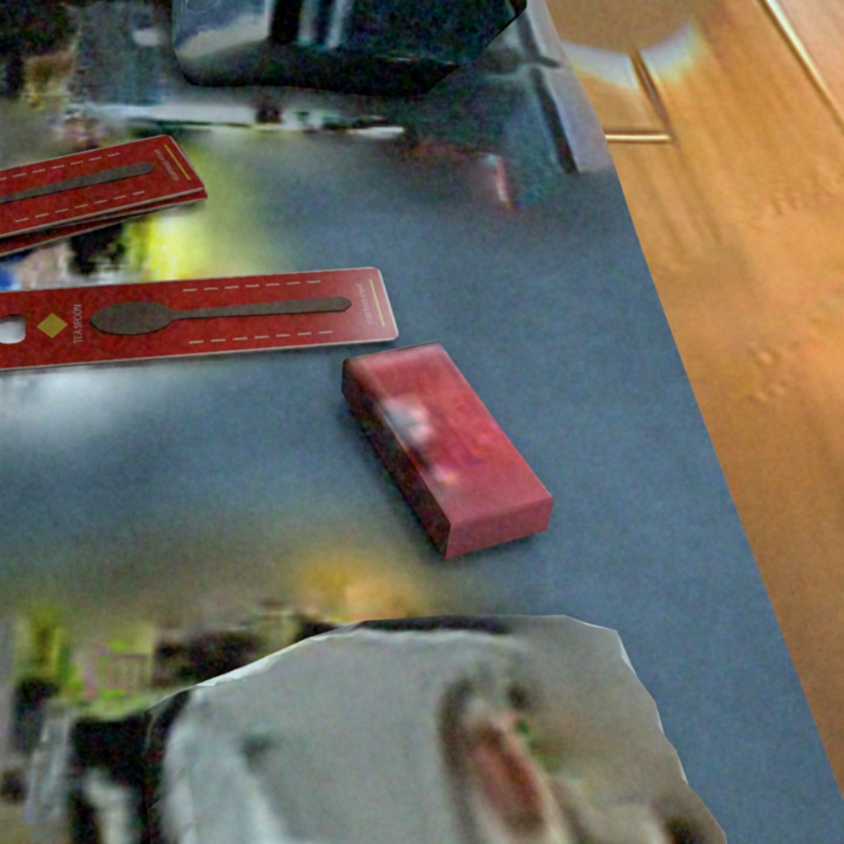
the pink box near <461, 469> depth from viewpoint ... 15 inches
